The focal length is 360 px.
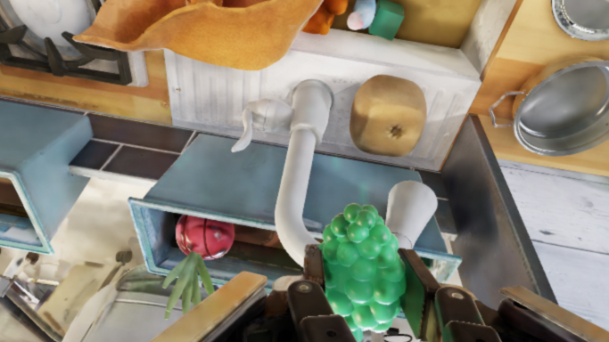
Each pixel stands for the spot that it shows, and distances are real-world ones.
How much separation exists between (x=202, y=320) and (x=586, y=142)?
413 millimetres

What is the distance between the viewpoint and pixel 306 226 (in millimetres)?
284

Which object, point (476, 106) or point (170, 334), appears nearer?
point (170, 334)

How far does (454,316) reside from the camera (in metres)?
0.107

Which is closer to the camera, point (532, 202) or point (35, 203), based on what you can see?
point (35, 203)

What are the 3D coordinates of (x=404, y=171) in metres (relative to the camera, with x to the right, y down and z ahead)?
(0.101, 0.001, 0.369)

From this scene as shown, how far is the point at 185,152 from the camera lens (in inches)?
13.52

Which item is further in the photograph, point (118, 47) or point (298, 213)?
point (118, 47)

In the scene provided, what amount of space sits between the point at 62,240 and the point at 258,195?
1709mm

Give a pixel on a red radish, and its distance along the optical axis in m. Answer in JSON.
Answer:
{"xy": [190, 234], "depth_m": 0.299}

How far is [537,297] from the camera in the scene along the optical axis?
0.376 ft

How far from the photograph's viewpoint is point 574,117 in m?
0.372

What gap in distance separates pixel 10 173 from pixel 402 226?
300 millimetres

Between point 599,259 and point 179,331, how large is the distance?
14.47 inches

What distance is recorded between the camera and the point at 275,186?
319 mm

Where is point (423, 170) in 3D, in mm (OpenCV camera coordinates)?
(141, 0, 430)

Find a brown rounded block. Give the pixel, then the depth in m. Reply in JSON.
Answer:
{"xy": [392, 103], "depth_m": 0.324}

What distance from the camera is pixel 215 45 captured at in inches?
12.72

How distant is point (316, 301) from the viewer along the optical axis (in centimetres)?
11.0

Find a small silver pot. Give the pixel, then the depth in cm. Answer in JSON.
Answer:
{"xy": [585, 109], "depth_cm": 36.6}
